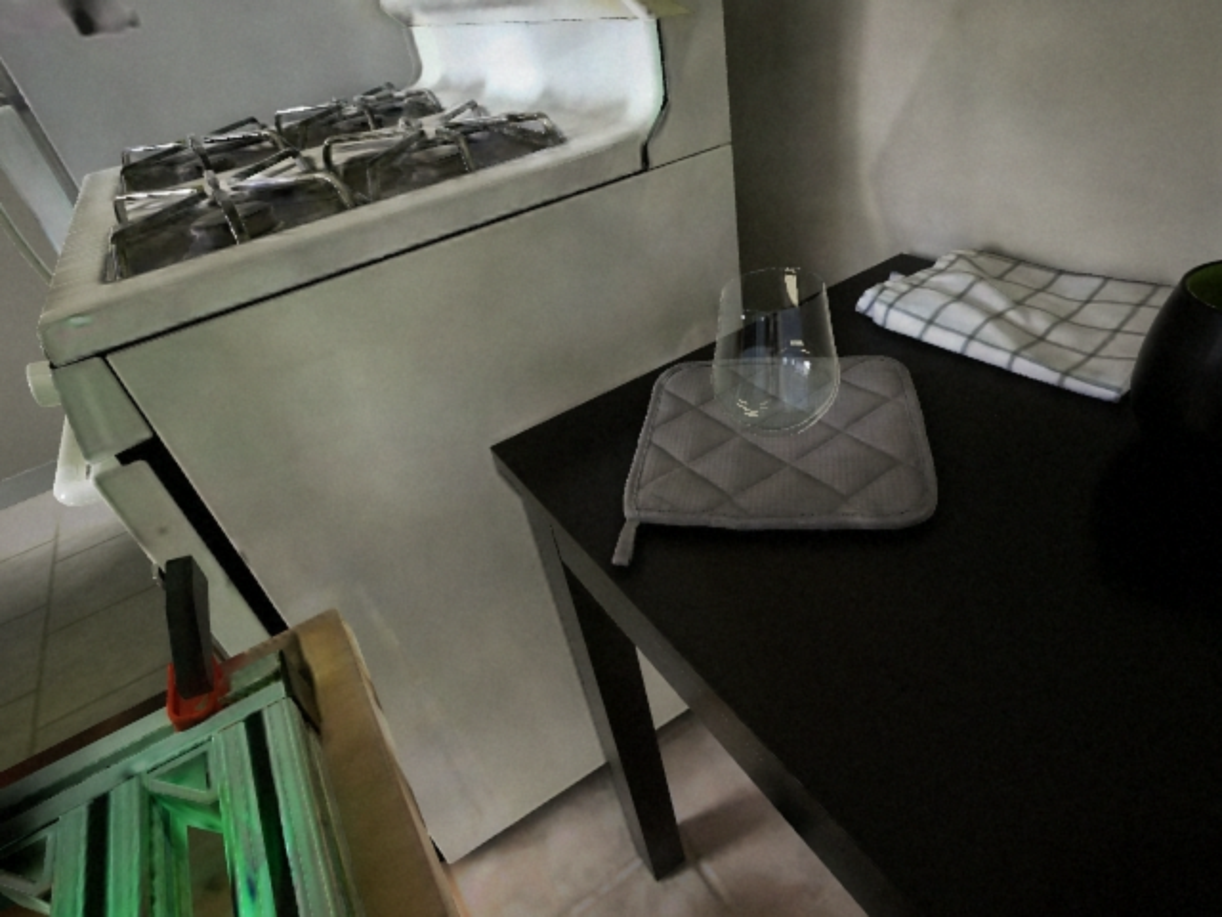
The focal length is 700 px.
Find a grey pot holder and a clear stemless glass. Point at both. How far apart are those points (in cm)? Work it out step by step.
Grey pot holder: pixel (841, 469), depth ≈ 47.7 cm
Clear stemless glass: pixel (760, 346), depth ≈ 45.8 cm
Difference across the image ≈ 9.9 cm
Depth difference = 47.7 − 45.8 = 1.9 cm
Total distance = √(difference across the image² + depth difference²) = √(9.9² + 1.9²) = 10.1 cm
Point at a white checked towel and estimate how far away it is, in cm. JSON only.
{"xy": [1053, 342], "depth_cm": 55.5}
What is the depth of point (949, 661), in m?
0.36
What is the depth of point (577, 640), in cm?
70.1
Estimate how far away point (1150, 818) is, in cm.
28.9
